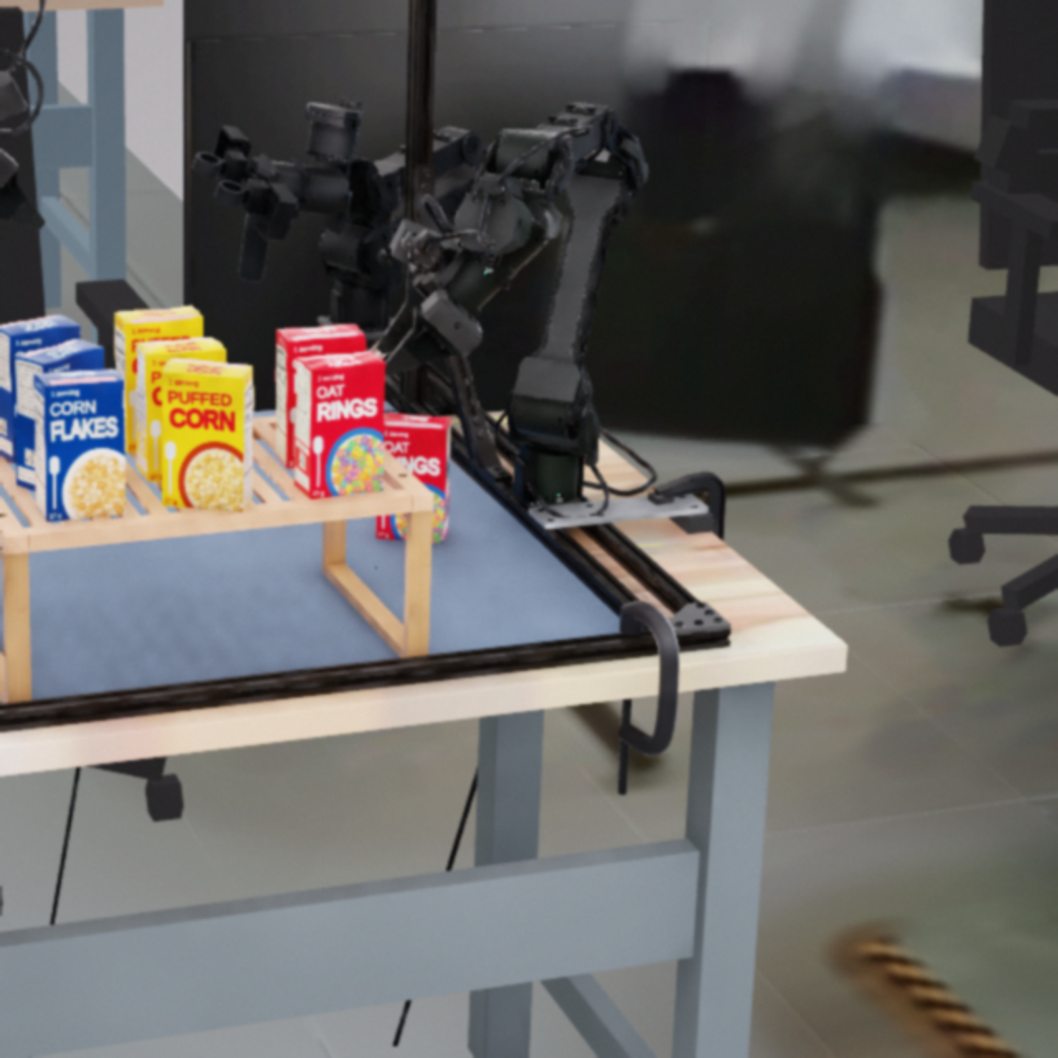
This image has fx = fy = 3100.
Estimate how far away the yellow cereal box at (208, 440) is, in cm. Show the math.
Real size ≈ 13.1 cm
Edges: (208, 362), (208, 508)
Apparent size = 508 − 362 = 146 px
Depth = focal length × real size / apparent size = 3100 × 13.1 / 146 = 278.2 cm
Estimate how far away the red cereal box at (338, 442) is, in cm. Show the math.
Real size ≈ 12.9 cm
Edges: (338, 495), (340, 353)
Apparent size = √((340 − 338)² + (495 − 353)²) = 142 px
Depth = focal length × real size / apparent size = 3100 × 12.9 / 142 = 281.6 cm
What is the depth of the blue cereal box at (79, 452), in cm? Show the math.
Real size ≈ 13.2 cm
Edges: (78, 370), (81, 518)
Apparent size = √((81 − 78)² + (518 − 370)²) = 148 px
Depth = focal length × real size / apparent size = 3100 × 13.2 / 148 = 276.5 cm
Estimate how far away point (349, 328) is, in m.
2.881
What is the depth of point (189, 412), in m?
2.747
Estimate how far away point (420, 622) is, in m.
2.878
